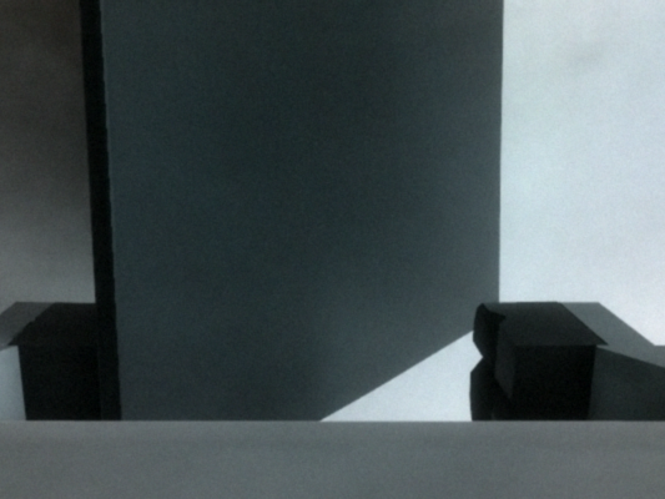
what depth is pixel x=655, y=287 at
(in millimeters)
Approx. 289 mm.
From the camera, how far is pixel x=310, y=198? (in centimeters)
Approx. 9.4 cm.
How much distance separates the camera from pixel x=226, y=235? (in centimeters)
Approx. 8.0 cm.
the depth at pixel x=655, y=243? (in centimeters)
Approx. 28.5 cm.
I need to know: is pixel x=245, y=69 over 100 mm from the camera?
Nope.
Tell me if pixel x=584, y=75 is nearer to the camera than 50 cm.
Yep.
